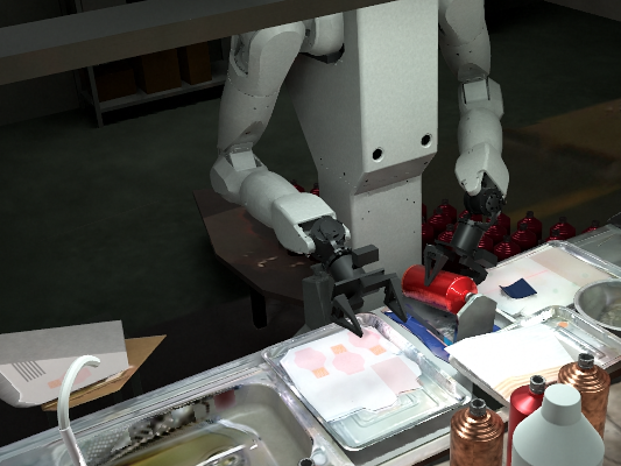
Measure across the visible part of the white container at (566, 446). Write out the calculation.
True size ≈ 11.7 cm
Endpoints: (512, 444), (604, 449)
Size in pixels = √((604 - 512)² + (449 - 444)²) = 92 px
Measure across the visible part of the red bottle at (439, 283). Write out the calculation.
True size ≈ 8.4 cm
Endpoints: (432, 307), (444, 270)
Size in pixels = √((444 - 432)² + (307 - 270)²) = 39 px
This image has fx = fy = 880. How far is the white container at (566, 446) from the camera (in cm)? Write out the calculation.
Distance from the camera = focal length · true size / size in pixels = 880 · 11.7 / 92 = 111.9 cm
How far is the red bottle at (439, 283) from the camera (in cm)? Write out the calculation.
Distance from the camera = focal length · true size / size in pixels = 880 · 8.4 / 39 = 189.5 cm
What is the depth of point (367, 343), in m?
1.850
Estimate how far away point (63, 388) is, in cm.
128.1
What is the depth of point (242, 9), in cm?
106.9
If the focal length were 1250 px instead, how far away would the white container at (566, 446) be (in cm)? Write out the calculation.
Distance from the camera = focal length · true size / size in pixels = 1250 · 11.7 / 92 = 159.0 cm
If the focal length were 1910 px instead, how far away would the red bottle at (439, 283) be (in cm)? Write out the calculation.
Distance from the camera = focal length · true size / size in pixels = 1910 · 8.4 / 39 = 411.4 cm
